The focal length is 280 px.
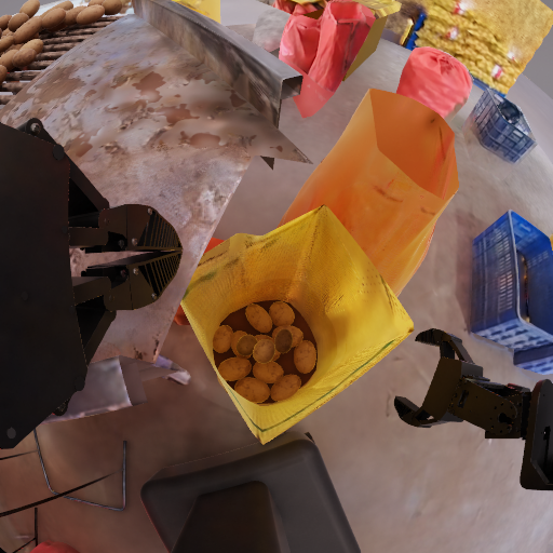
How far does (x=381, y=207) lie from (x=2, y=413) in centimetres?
42.8

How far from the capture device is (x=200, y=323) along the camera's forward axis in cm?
41.4

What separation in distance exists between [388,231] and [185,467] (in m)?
0.739

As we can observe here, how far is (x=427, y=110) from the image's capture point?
0.410 m

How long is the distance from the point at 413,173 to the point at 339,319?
16.10 inches

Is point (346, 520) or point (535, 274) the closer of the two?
point (346, 520)

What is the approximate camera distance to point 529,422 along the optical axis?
0.496ft

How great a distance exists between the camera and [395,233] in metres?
0.401

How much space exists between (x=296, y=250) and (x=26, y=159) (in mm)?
354

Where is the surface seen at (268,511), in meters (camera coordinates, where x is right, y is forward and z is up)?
(-0.014, 0.372, -0.413)

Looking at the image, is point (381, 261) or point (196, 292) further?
point (381, 261)

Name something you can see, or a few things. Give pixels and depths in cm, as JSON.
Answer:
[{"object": "blue plastic crate", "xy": [508, 293], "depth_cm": 78.6}, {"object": "potato", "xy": [267, 352], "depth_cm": 44.6}]

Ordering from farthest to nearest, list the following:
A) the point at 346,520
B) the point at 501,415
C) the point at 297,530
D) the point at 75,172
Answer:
the point at 346,520 > the point at 297,530 > the point at 501,415 > the point at 75,172

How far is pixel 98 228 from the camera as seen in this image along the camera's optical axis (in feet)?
0.317

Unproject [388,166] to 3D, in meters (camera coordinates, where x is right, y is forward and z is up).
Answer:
(0.147, 0.329, 0.144)

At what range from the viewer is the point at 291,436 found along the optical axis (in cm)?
64.3

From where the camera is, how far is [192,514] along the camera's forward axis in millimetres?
387

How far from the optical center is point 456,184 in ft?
1.107
